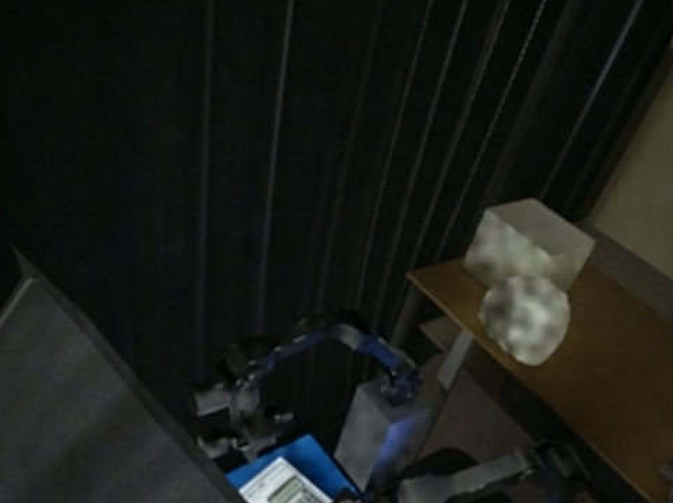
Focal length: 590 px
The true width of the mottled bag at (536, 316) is 0.8 feet.
